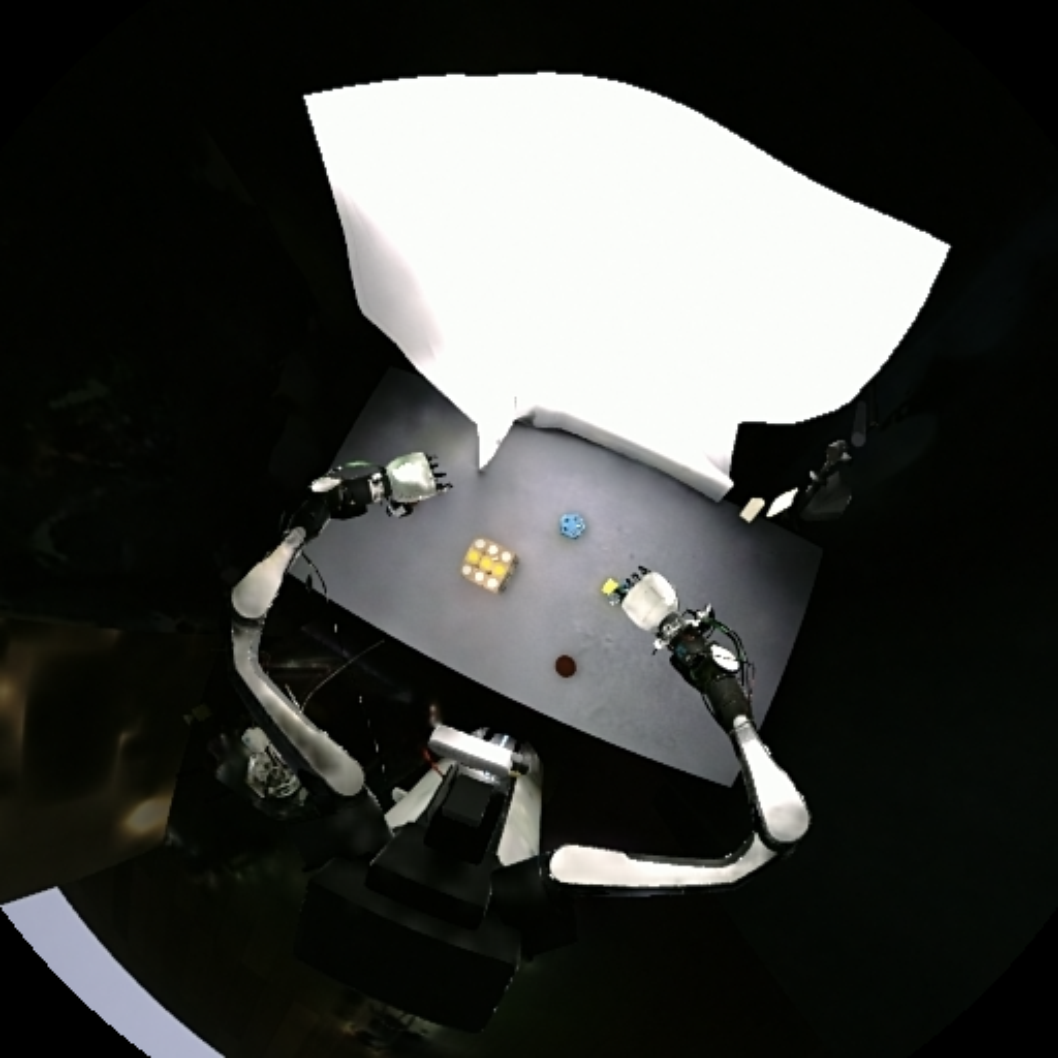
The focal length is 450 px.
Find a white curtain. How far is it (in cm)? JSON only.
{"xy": [670, 447], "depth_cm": 84.2}
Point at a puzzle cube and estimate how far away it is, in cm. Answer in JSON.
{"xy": [499, 565], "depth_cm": 88.0}
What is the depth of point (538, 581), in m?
0.956
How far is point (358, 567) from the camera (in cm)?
99.2
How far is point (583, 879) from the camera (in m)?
0.423
